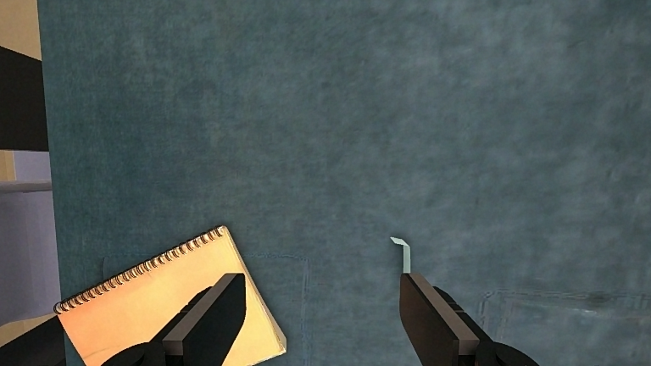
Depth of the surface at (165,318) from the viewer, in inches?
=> 9.5 inches
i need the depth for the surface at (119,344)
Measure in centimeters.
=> 24.4 centimeters
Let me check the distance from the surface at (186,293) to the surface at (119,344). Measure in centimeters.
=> 10.0 centimeters
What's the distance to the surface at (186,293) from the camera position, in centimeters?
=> 23.8 centimeters
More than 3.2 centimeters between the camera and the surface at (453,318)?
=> Yes
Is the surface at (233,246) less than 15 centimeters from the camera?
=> No
